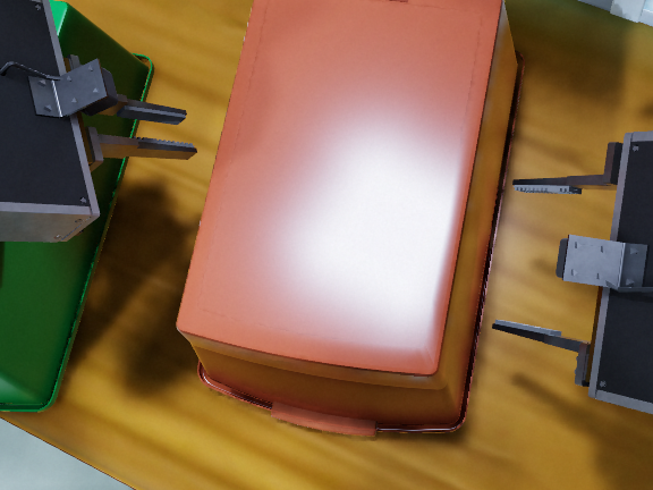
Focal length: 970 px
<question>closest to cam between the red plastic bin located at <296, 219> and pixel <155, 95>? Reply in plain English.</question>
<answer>The red plastic bin located at <296, 219> is nearer the lens.</answer>
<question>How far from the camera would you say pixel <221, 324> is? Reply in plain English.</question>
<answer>Roughly 66.4 centimetres from the viewpoint.</answer>
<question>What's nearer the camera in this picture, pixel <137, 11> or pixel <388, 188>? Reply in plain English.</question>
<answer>The nearer one is pixel <388, 188>.</answer>
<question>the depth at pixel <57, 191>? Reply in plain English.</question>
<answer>59.1 centimetres, roughly.</answer>
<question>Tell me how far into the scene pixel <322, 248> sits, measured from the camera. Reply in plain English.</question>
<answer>The camera is 66.6 centimetres from pixel <322, 248>.</answer>
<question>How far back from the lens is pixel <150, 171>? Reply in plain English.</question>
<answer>Approximately 85.1 centimetres.</answer>
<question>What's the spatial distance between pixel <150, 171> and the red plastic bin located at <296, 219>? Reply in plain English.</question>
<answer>Just about 22.6 centimetres.</answer>
